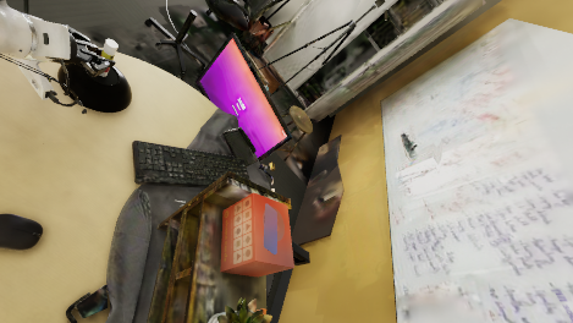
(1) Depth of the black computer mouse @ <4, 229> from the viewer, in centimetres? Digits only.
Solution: 38.1
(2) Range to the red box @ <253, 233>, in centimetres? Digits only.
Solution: 41.3
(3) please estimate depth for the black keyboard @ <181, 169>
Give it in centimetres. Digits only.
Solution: 75.1
